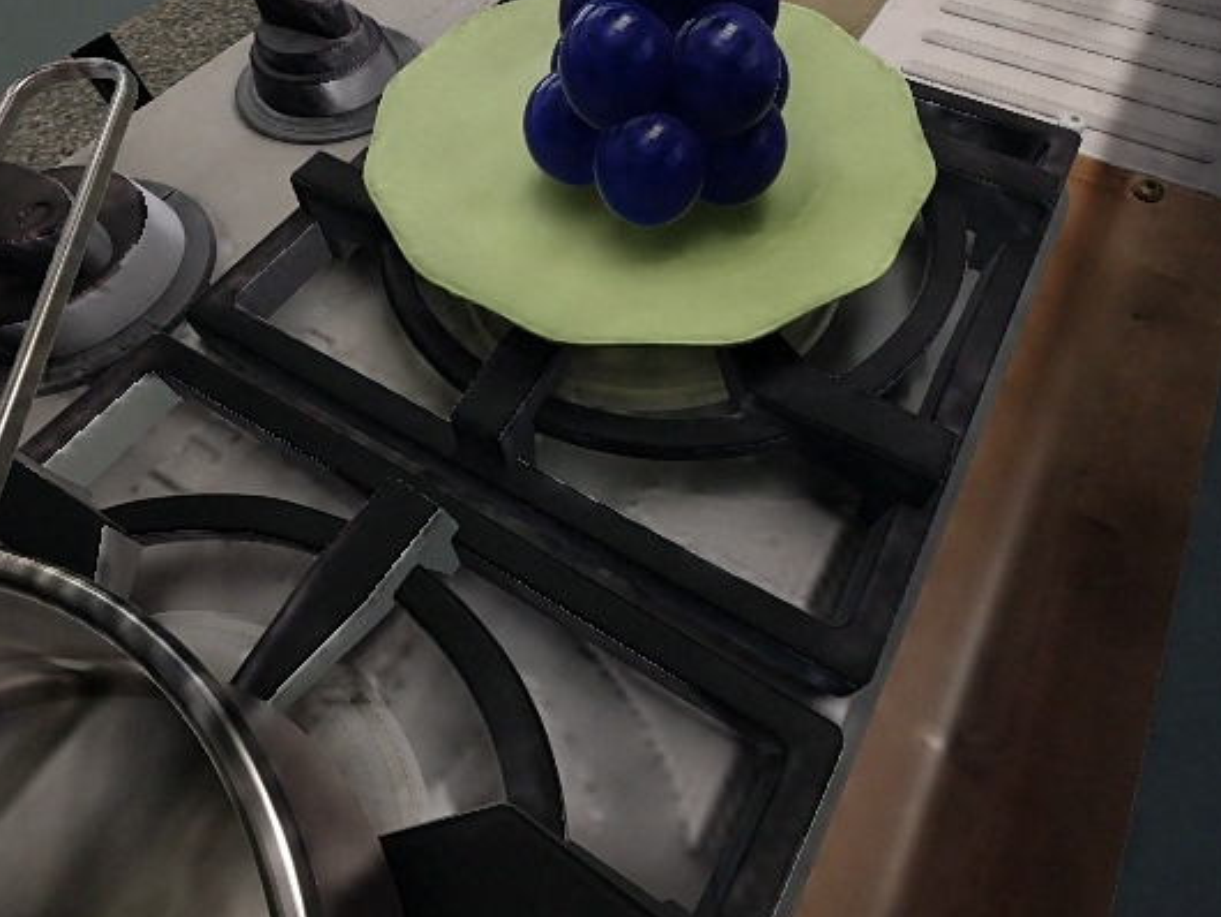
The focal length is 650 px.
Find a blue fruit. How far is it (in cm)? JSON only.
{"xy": [636, 93], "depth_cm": 9.2}
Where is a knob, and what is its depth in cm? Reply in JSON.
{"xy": [330, 51], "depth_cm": 15.3}
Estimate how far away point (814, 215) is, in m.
0.110
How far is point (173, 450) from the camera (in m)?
0.119
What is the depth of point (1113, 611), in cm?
11.5
